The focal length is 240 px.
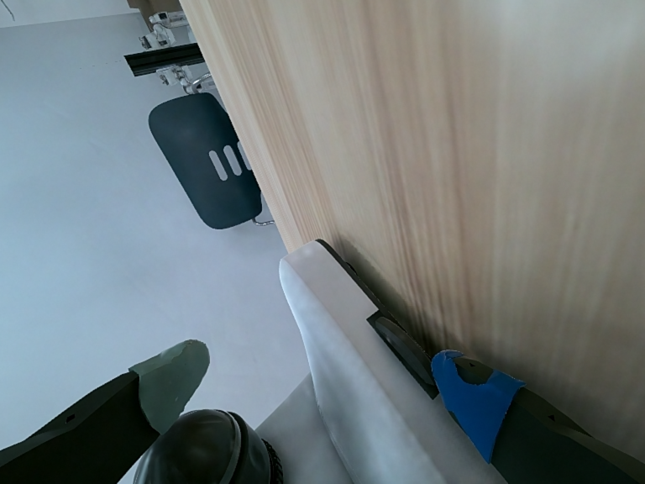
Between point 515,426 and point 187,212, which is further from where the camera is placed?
point 187,212

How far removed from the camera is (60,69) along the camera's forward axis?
4.089 feet

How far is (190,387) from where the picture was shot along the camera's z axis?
0.096 metres

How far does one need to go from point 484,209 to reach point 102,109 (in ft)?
5.609

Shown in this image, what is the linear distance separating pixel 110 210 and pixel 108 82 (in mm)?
794

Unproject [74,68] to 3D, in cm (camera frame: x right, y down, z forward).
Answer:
(-129.8, -90.7, 126.3)

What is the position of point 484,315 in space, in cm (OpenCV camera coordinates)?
(6.2, 2.8, 9.2)

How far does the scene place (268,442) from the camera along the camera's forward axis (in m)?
0.155

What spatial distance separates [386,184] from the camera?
0.102 metres

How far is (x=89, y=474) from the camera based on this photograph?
0.067 metres

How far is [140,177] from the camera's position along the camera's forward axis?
1071mm

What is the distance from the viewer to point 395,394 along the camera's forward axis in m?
0.107

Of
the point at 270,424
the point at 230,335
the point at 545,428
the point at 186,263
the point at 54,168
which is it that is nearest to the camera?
the point at 545,428

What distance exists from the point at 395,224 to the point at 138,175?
1.318 m

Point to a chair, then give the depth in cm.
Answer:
[236, 196], 93.1 cm

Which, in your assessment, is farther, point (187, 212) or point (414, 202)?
point (187, 212)

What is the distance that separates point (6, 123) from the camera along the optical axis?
1070 mm

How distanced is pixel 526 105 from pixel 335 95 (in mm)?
71
